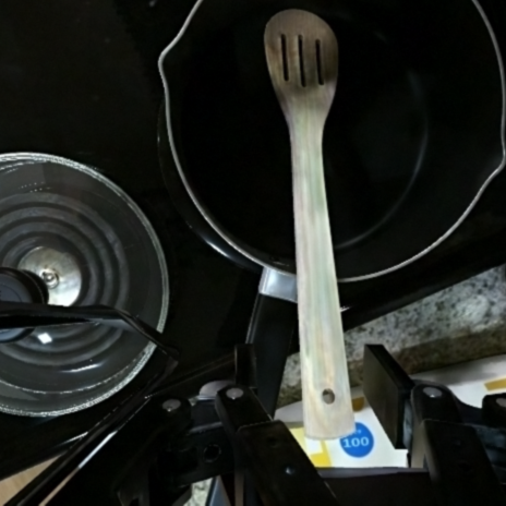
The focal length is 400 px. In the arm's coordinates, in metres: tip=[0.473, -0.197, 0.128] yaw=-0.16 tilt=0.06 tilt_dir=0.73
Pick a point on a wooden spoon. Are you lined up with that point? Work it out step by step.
Wooden spoon: pixel (311, 239)
Spot straight below the gripper: (274, 301)
Offset right in the image ≈ 0.020 m
Offset up in the image ≈ 0.044 m
Image right, in the arm's axes = (cos(yaw), sin(yaw)) = (cos(-0.16), sin(-0.16)) = (0.987, -0.159)
Image up, in the arm's axes = (-sin(yaw), cos(yaw)) = (0.159, 0.987)
Move = offset right * image right + offset up * image up = 0.020 * (0.987, -0.159) + 0.044 * (0.159, 0.987) = (0.027, 0.040) m
Goal = tip + move = (0.473, -0.197) + (0.027, 0.040) = (0.500, -0.157) m
Distance to move = sqrt(0.027^2 + 0.040^2) = 0.048 m
Lined up (within 0.02 m)? 0.048 >= 0.02, so no
